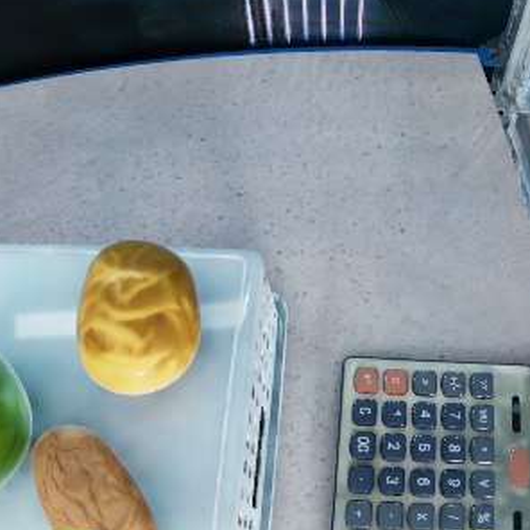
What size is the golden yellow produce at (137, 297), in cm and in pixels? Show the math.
Actual span ≈ 7.9 cm
Edges: (137, 240), (137, 393)
Span in pixels = 393 - 240 = 153 px
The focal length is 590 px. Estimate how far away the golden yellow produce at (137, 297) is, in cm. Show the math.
Distance = focal length × actual span / span in pixels = 590 × 7.9 / 153 = 30.5 cm
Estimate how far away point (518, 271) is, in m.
0.44
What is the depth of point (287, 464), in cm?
38.6
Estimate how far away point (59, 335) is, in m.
0.34
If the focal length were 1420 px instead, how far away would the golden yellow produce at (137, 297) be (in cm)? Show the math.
Distance = focal length × actual span / span in pixels = 1420 × 7.9 / 153 = 73.3 cm
